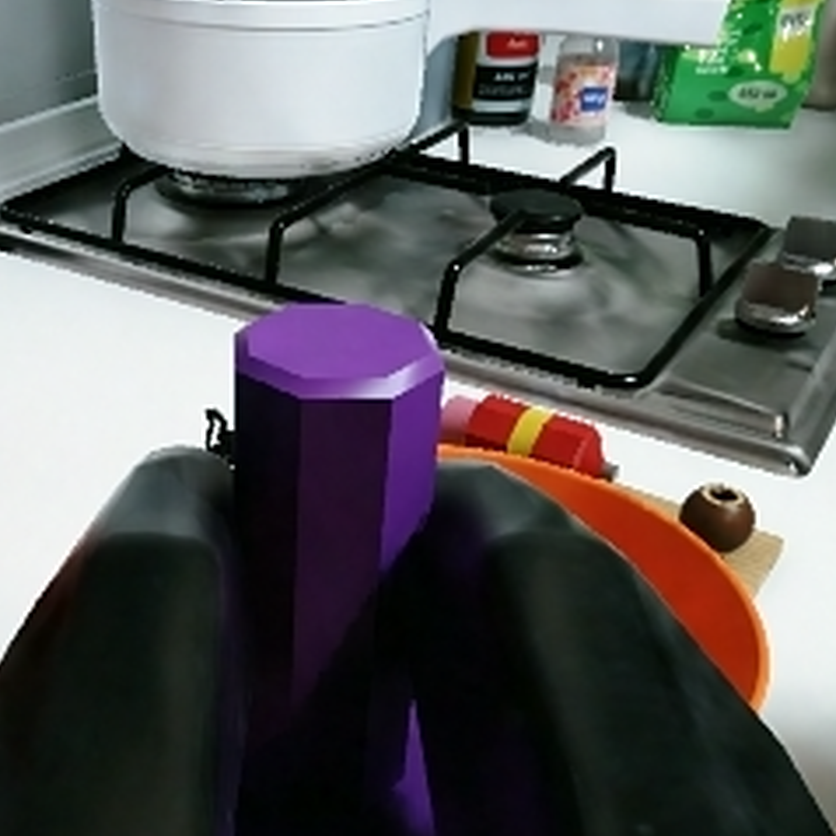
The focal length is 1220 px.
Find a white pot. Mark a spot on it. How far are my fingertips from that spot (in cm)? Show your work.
Where the fingertips would meet: pixel (320, 501), depth ≈ 10.7 cm
White pot: pixel (208, 29), depth ≈ 61.8 cm
Forward = object depth − fingertip depth = 61.8 − 10.7 = 51.1 cm
Right of the fingertips ≈ -2.7 cm
Down from the fingertips ≈ -23.2 cm
Distance = √(forward² + right² + down²) = √(51.1² + (-2.7)² + (-23.2)²) = 56.2 cm
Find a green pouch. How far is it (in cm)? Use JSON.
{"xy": [771, 54], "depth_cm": 90.4}
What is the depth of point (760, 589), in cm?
42.7
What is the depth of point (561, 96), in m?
0.88
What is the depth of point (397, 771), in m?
0.11
